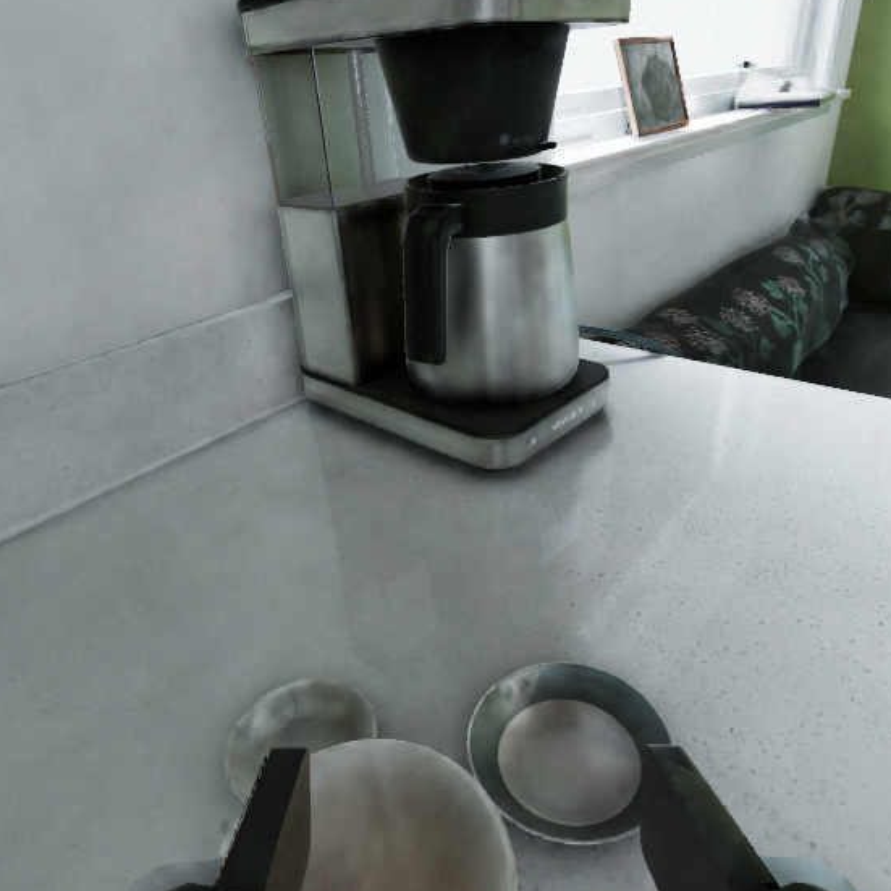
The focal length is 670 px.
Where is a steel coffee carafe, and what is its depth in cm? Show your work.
Position in the image: (466, 320)
Edge pixels: (482, 189), (496, 405)
Apparent size = √((496 - 482)² + (405 - 189)²) = 216 px
True size ≈ 16.5 cm
Distance from the camera = focal length × true size / apparent size = 670 × 16.5 / 216 = 51.2 cm
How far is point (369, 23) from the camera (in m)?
0.430
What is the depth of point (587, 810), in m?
0.284
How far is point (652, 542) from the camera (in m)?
0.445
